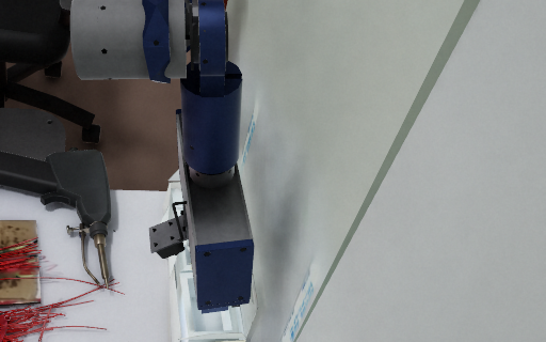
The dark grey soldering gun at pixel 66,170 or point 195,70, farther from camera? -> Looking at the dark grey soldering gun at pixel 66,170 and point 195,70, the one further back is the dark grey soldering gun at pixel 66,170.
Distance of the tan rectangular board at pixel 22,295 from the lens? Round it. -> Looking through the camera, the tan rectangular board at pixel 22,295 is about 69 centimeters away.
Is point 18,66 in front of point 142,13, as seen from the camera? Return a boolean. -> false
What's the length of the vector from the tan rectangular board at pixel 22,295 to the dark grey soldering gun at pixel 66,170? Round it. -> Straight-line distance, the tan rectangular board at pixel 22,295 to the dark grey soldering gun at pixel 66,170: 16 centimeters.
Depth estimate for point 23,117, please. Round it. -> The scene depth at point 23,117 is 138 centimeters.
